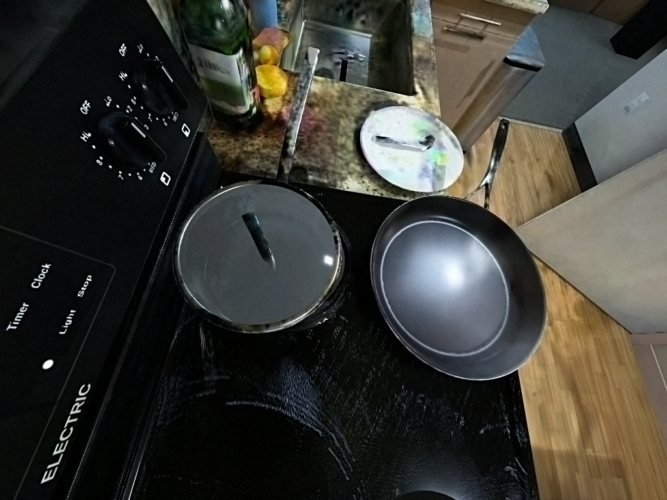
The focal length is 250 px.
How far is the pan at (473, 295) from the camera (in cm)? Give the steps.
Actual span: about 29.9 cm
Edges: (370, 275), (523, 243)
Span in pixels = sqrt((523 - 370)^2 + (275 - 243)^2) = 156 px
Distance = focal length * actual span / span in pixels = 250 * 29.9 / 156 = 47.9 cm
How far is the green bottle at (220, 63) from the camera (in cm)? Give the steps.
Actual span: about 11.3 cm
Edges: (196, 67), (253, 58)
Span in pixels = sqrt((253 - 196)^2 + (67 - 58)^2) = 58 px
Distance = focal length * actual span / span in pixels = 250 * 11.3 / 58 = 48.7 cm
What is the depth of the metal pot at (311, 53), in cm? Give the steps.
Actual span: about 22.2 cm
Edges: (282, 182), (312, 47)
Span in pixels = sqrt((312 - 282)^2 + (182 - 47)^2) = 138 px
Distance = focal length * actual span / span in pixels = 250 * 22.2 / 138 = 40.2 cm
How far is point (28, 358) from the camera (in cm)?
16.8
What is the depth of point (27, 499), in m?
0.171
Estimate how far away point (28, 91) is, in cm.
16.2
